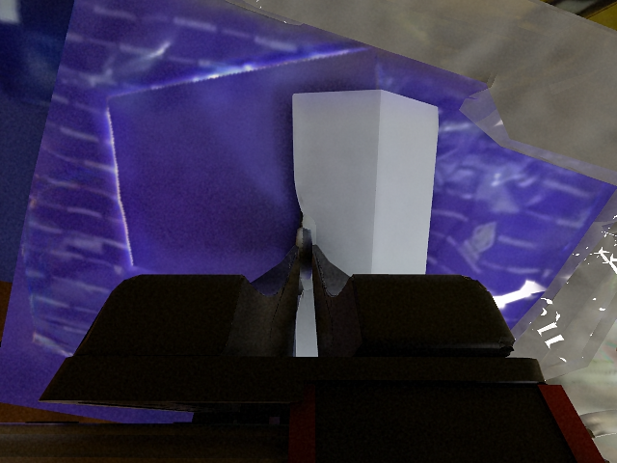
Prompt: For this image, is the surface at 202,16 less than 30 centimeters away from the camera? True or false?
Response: true

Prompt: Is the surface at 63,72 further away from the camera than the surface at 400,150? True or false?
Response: true

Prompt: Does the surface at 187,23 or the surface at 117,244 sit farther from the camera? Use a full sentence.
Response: As for the surface at 187,23 and the surface at 117,244, the farther away is the surface at 117,244.

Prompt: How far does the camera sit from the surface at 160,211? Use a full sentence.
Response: The camera is separated from the surface at 160,211 by 17.6 centimeters.

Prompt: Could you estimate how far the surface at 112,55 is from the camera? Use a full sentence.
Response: In camera coordinates, the surface at 112,55 has a depth of 16.2 centimeters.

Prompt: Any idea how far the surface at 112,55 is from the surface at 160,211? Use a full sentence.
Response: The surface at 112,55 and the surface at 160,211 are 11.1 centimeters apart.

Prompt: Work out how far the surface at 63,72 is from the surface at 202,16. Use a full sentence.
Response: The 3D distance between the surface at 63,72 and the surface at 202,16 comes to 10.8 centimeters.

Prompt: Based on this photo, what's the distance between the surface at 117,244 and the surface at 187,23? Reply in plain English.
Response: Straight-line distance, the surface at 117,244 to the surface at 187,23: 16.6 centimeters.

